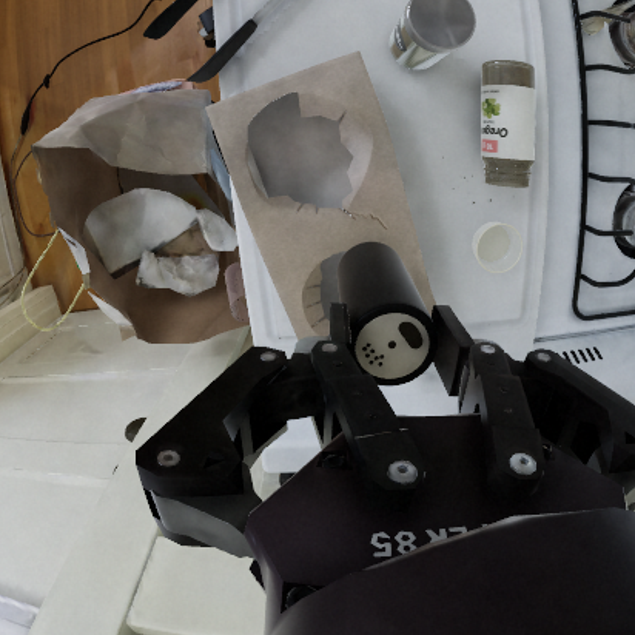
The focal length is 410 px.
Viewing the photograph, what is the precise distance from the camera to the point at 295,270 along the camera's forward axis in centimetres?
28.5

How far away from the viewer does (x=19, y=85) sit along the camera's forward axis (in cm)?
110.0

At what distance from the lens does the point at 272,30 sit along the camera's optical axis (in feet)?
0.91

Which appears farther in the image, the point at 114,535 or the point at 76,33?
the point at 76,33

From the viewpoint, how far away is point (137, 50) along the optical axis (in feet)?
3.52

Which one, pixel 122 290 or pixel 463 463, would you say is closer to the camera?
pixel 463 463

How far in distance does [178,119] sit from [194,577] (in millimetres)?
523

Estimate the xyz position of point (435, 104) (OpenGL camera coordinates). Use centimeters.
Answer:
(9.8, 17.5, -29.9)

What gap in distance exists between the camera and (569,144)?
1.113 feet

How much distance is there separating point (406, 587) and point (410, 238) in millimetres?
254

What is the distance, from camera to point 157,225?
1.717ft

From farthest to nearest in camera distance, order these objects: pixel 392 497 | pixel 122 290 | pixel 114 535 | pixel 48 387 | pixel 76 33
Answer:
pixel 76 33 → pixel 48 387 → pixel 122 290 → pixel 114 535 → pixel 392 497

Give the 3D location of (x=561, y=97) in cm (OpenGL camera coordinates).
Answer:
(24.5, 21.6, -32.0)

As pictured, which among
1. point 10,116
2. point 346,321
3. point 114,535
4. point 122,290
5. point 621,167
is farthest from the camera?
point 10,116

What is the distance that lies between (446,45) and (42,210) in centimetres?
159.6

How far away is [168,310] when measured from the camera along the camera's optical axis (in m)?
0.61

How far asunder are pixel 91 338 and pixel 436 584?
1386 millimetres

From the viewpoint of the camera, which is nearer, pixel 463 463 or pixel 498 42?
pixel 463 463

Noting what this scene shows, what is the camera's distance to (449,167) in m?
0.32

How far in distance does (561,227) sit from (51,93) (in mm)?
1602

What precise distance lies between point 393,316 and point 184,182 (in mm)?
540

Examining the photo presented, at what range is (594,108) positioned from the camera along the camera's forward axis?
0.34m

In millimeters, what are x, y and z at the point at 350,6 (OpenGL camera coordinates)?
(26, 251, -267)
